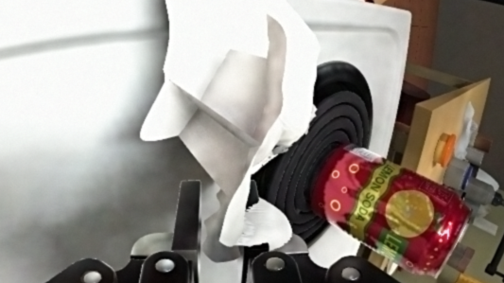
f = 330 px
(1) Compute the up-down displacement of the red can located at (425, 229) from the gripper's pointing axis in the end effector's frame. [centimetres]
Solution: Jog 5.3 cm down.
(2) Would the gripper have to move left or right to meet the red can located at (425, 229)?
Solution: Confirmed: right.
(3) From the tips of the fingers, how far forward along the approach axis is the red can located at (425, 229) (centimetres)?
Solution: Around 3.0 cm forward.
